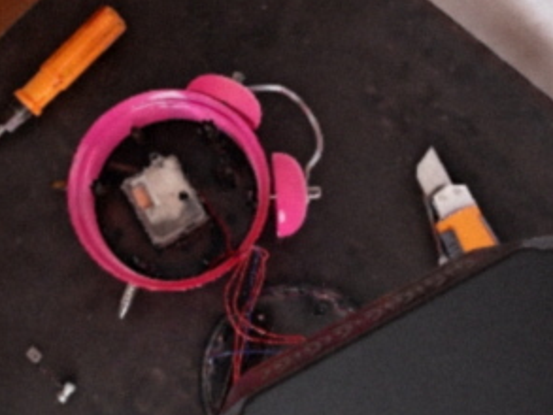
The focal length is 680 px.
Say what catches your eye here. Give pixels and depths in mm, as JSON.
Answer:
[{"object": "orange screwdriver", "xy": [59, 70], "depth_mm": 429}, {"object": "pink alarm clock", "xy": [121, 204], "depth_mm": 418}]

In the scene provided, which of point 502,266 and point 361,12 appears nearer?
point 502,266

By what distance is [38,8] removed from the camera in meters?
0.46

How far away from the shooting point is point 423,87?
45.6 cm

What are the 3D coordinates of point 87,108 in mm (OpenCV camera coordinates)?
(-128, -67, 447)

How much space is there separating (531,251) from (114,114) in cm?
28.7

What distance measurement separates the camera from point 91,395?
420mm

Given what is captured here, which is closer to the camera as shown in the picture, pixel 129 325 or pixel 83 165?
pixel 83 165

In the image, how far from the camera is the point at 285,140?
1.469 ft

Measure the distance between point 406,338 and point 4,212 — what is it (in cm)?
35.0

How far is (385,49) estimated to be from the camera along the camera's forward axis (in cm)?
45.9

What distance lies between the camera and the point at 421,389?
15.4cm

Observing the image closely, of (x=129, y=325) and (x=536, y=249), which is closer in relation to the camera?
(x=536, y=249)

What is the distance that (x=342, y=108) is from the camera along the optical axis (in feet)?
1.48

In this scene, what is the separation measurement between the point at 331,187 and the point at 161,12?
168 millimetres

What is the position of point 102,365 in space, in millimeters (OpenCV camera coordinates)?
(-109, 98, 423)

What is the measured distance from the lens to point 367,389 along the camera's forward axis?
153 mm

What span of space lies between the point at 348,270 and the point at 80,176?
0.575ft
